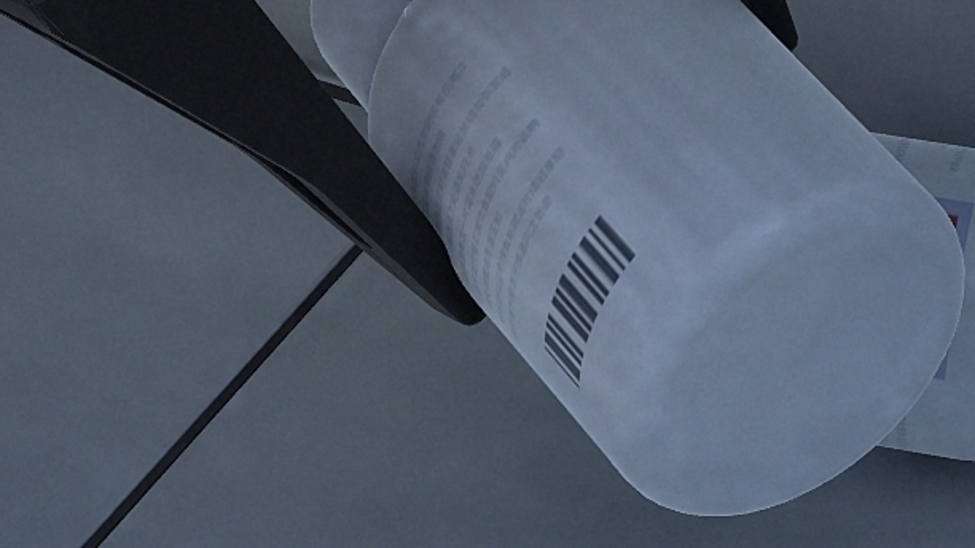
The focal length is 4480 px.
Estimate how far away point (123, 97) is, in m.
0.810
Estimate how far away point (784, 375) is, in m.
0.530
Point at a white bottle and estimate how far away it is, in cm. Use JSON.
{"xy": [607, 128], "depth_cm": 52.9}
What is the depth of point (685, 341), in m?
0.515
